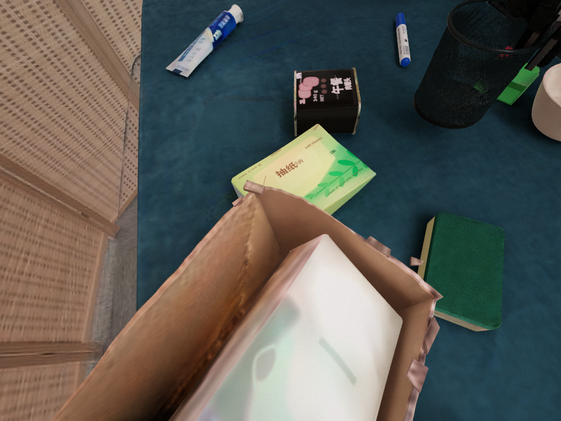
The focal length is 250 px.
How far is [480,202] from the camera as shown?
0.31 metres

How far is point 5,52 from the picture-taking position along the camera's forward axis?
66.6 cm

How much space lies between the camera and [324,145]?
0.984 ft

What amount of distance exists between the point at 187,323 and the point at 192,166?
0.804 ft

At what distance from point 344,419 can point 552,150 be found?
439 millimetres

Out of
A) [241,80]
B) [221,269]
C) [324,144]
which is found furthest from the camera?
[241,80]

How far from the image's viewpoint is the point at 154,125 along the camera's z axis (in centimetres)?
41.9

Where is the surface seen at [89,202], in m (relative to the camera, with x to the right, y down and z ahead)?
(-0.766, -0.034, 1.015)

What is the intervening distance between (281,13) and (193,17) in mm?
197

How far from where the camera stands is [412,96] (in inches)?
15.87

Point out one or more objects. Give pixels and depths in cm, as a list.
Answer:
- black tin can [334,102]: 33.3 cm
- blue marker [404,62]: 42.5 cm
- blue white toothpaste tube [228,25]: 49.9 cm
- black pen holder [496,73]: 24.4 cm

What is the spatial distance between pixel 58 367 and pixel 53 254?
352 mm

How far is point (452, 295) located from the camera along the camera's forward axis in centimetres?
24.2

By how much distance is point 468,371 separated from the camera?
0.24 metres

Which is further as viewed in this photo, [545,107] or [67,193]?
[67,193]

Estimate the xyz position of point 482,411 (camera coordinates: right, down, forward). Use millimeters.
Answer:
(179, 178, 224)

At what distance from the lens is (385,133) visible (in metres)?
0.37

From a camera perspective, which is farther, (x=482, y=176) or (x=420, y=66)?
(x=420, y=66)
